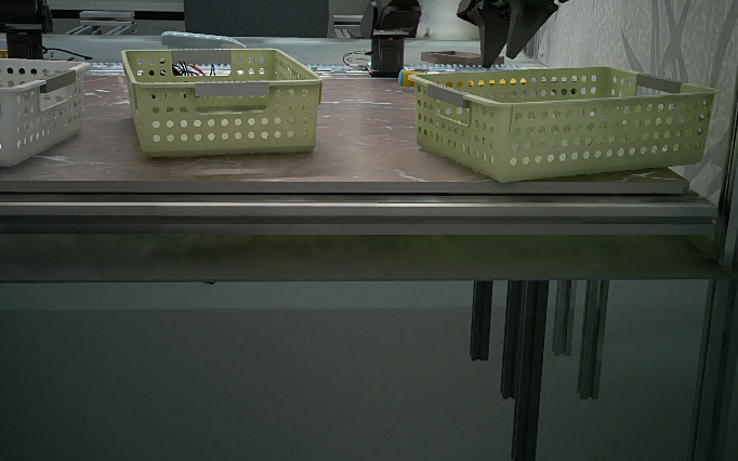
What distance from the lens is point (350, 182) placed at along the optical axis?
1.013 metres

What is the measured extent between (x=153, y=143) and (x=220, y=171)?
92 millimetres

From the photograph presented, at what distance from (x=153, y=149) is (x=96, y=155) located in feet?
0.224

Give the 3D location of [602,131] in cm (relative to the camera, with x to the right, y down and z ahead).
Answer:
(24.3, -10.3, 104.2)

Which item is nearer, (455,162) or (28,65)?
(455,162)

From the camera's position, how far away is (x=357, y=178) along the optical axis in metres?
1.028

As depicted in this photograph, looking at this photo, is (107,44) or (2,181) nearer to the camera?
(2,181)

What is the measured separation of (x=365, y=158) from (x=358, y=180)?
0.324 ft

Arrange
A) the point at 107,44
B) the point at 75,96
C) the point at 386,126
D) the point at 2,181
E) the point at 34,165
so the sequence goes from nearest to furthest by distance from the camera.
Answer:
the point at 2,181 → the point at 34,165 → the point at 75,96 → the point at 386,126 → the point at 107,44

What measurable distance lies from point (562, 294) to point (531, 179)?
1.432 m

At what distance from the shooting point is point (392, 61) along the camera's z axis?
1.687m

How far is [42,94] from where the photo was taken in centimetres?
120.5

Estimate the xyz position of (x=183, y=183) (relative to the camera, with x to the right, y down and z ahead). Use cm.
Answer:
(-18.5, -4.7, 100.1)

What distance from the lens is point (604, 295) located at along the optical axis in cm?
217.2

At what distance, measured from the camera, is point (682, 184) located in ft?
3.412

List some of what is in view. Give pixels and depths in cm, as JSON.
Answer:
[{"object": "green basket", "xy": [480, 152], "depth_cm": 103.4}, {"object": "brown rectangular tray", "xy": [452, 56], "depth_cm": 182.0}]

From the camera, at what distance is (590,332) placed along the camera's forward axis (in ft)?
7.204

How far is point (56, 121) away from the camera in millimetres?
1123
